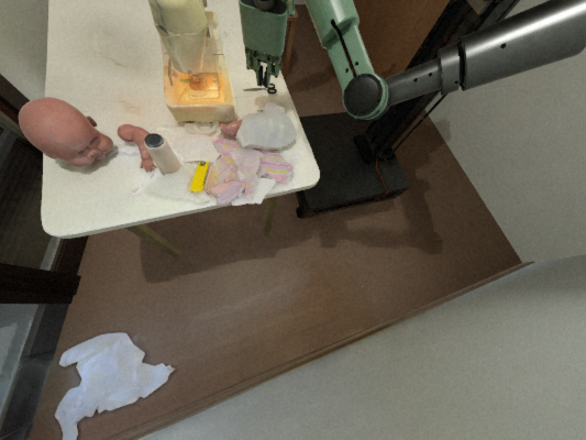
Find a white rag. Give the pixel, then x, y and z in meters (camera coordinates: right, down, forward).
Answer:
(100, 362), at (-0.855, 0.630, 0.992)

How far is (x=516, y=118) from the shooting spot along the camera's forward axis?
1.42m

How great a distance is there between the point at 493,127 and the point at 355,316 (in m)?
1.57

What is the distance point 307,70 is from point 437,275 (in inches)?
73.13

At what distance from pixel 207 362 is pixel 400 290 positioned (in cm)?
112.9

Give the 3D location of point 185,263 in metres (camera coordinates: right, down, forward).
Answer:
(-0.586, 0.235, 1.217)

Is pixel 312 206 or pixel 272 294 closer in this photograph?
pixel 312 206

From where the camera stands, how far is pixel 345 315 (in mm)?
1264

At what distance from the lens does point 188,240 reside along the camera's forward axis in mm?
1262

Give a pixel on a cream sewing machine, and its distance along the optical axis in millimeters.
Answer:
(188, 85), 613 millimeters

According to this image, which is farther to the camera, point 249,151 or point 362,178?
point 362,178

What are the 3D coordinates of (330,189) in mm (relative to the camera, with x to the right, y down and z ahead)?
(180, -148, 1100)

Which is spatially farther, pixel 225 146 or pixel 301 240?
pixel 301 240

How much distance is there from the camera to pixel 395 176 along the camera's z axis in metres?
1.20

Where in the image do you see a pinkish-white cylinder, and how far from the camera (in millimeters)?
[152, 141], 483 millimeters

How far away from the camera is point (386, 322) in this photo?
1.27m

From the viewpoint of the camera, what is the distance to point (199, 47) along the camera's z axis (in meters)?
0.50

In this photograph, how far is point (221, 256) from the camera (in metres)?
1.26

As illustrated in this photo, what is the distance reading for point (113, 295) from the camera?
1.11m

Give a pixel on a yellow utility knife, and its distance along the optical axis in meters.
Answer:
(196,180), 0.589 meters

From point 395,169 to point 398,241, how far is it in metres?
0.51

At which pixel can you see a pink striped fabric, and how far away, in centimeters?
(242,163), 62.1 centimeters
